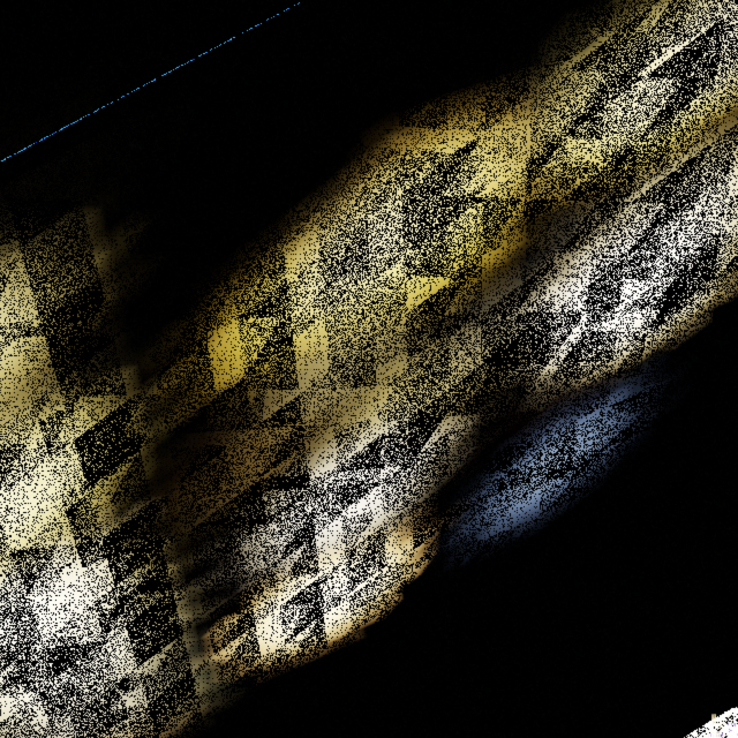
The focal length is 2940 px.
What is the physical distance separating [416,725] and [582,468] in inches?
8.22

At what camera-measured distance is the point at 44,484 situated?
4.998 ft

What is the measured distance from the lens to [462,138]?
1.470 m

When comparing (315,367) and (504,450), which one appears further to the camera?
(315,367)

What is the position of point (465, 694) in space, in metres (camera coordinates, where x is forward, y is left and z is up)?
(2.218, -0.073, -0.246)

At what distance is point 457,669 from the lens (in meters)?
1.314

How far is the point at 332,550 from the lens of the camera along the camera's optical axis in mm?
1826

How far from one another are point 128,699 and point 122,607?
0.806 m

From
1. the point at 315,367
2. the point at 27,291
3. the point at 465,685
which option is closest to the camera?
the point at 27,291

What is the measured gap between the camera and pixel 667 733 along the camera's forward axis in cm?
264.9

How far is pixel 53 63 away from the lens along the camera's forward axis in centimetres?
120.9

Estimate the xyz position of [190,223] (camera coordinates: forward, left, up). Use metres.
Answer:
(1.384, 0.084, 0.069)

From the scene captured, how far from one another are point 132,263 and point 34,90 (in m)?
0.643

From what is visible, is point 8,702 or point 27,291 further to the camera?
point 8,702

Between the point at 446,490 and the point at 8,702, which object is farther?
the point at 8,702

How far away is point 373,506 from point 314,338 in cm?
26.4

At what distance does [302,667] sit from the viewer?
1968 mm

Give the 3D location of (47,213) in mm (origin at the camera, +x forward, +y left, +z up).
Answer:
(794, 87, 42)

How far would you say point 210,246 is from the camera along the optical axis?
141.3 cm

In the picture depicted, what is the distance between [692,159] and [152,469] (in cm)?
63.4

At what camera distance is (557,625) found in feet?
4.410

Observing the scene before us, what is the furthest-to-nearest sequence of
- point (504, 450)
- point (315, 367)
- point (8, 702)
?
1. point (8, 702)
2. point (315, 367)
3. point (504, 450)

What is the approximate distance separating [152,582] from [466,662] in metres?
0.303
